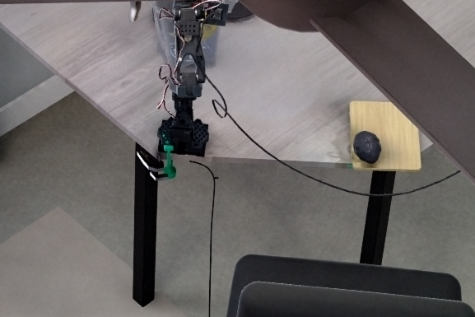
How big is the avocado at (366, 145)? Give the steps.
True span ≈ 6.5 cm
Edge pixels: (362, 160), (371, 132)
Span in pixels = √((371 - 362)² + (160 - 132)²) = 29 px
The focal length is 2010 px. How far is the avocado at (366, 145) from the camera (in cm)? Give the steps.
Distance = focal length · true span / span in pixels = 2010 · 6.5 / 29 = 450.5 cm
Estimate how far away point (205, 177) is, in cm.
526.8
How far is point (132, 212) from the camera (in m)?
5.164
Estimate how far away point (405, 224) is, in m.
5.207
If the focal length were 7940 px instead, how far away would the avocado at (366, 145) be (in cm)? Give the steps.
Distance = focal length · true span / span in pixels = 7940 · 6.5 / 29 = 1779.7 cm
